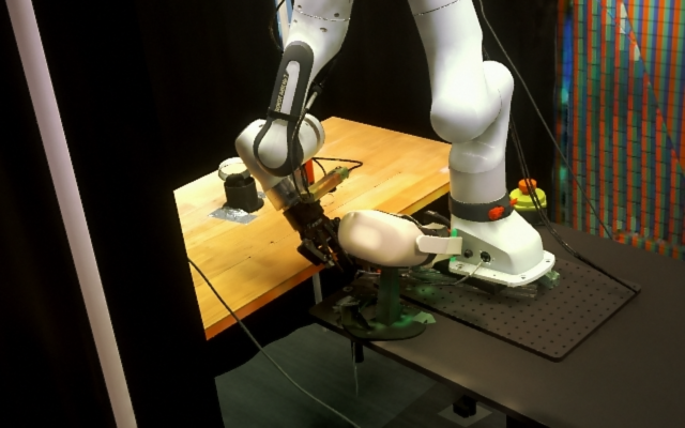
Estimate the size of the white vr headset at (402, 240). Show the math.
True size ≈ 24.1 cm
Edge pixels: (338, 227), (461, 253)
Apparent size = √((461 − 338)² + (253 − 227)²) = 126 px
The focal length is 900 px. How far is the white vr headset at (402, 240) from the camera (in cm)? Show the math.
Distance from the camera = focal length × true size / apparent size = 900 × 24.1 / 126 = 172.1 cm
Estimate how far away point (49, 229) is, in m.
1.528
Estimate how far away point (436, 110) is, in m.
1.637
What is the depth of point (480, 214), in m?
1.759
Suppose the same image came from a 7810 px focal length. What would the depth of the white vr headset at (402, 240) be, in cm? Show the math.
Distance from the camera = focal length × true size / apparent size = 7810 × 24.1 / 126 = 1493.8 cm
